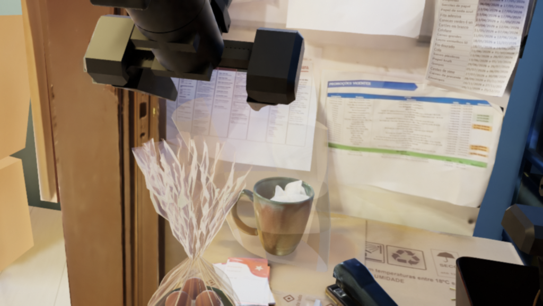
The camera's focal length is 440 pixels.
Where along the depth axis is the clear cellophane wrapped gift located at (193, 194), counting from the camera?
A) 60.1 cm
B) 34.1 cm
B
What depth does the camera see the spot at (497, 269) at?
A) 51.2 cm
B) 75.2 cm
A
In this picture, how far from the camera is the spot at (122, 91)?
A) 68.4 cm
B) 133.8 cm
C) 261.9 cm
A
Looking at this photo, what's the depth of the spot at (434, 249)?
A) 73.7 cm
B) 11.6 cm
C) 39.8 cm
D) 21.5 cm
A
